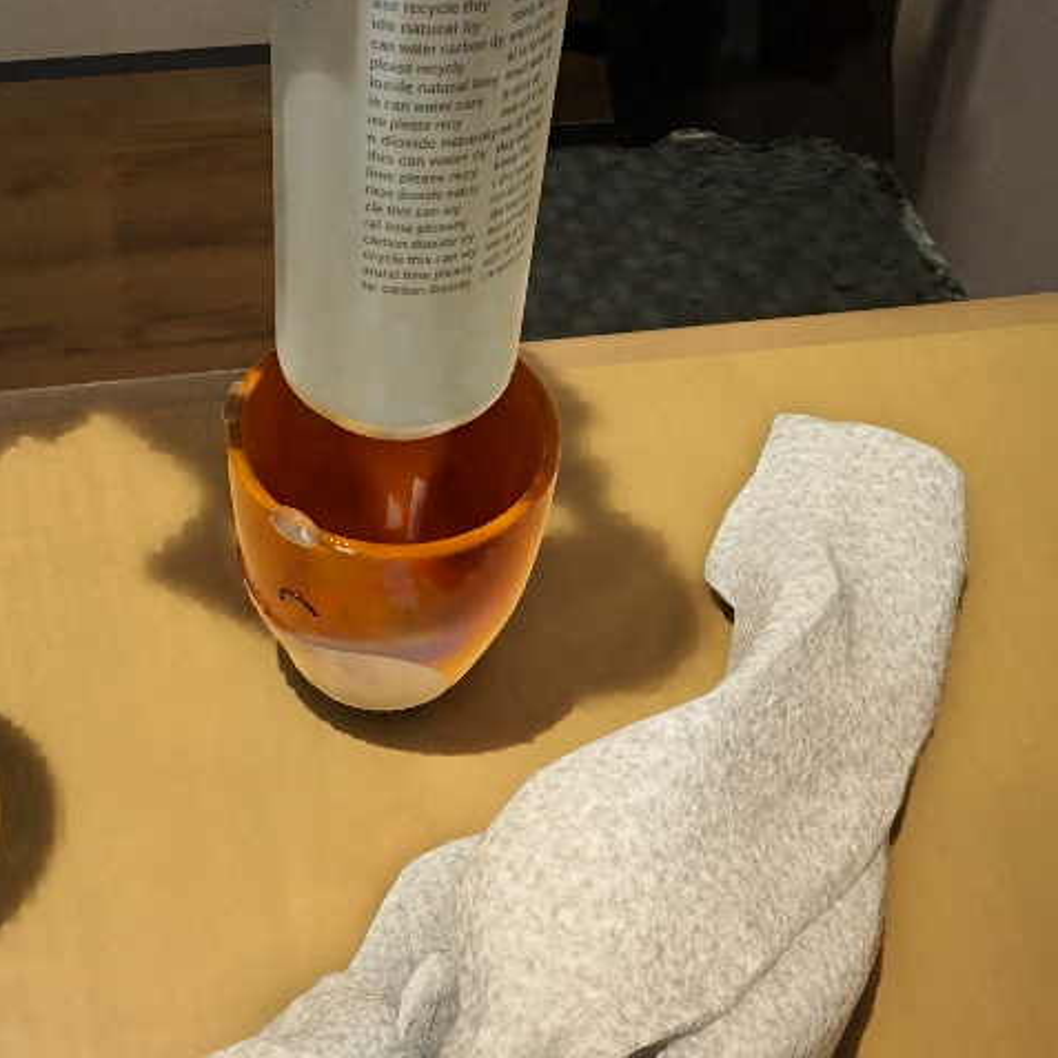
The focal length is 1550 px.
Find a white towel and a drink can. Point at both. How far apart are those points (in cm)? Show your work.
White towel: pixel (850, 595), depth ≈ 44.9 cm
Drink can: pixel (449, 125), depth ≈ 29.3 cm
Difference across the image ≈ 15.9 cm
Depth difference = 44.9 - 29.3 = 15.6 cm
Distance = sqrt(difference across the image^2 + depth difference^2) = sqrt(15.9^2 + 15.6^2) = 22.3 cm
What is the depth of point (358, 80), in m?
0.288
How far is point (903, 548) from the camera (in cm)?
47.0
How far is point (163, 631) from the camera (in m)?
0.470
